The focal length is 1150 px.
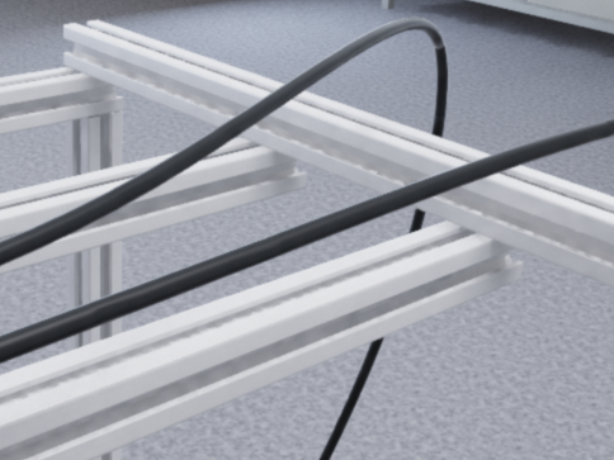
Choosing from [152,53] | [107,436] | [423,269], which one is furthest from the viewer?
[152,53]

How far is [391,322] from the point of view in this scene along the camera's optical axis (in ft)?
1.149

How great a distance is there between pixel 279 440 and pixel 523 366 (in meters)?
0.391

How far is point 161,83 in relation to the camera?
493mm

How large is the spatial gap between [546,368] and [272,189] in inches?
47.41

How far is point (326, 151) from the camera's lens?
1.401ft

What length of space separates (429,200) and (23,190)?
0.451 feet

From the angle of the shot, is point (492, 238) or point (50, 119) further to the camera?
point (50, 119)

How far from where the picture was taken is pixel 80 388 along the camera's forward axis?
0.899 feet

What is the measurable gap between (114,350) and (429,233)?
125mm

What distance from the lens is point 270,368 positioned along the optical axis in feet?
1.041

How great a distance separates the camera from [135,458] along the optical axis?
1.324m

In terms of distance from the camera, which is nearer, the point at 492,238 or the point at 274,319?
the point at 274,319

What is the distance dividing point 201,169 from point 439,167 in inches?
3.55

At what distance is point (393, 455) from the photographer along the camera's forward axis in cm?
136.7

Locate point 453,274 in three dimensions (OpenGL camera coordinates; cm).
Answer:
(4.7, -1.4, -37.7)

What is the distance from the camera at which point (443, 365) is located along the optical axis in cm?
157.4

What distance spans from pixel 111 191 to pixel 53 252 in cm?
16.4

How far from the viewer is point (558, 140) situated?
26.5cm

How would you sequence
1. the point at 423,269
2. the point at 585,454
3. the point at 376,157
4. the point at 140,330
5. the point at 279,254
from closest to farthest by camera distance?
the point at 279,254, the point at 140,330, the point at 423,269, the point at 376,157, the point at 585,454

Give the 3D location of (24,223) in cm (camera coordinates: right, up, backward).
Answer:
(-9.2, 0.2, -37.2)

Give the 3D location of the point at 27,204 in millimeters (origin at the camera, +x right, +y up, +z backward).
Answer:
(-92, 8, -377)

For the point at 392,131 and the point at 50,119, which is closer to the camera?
the point at 392,131
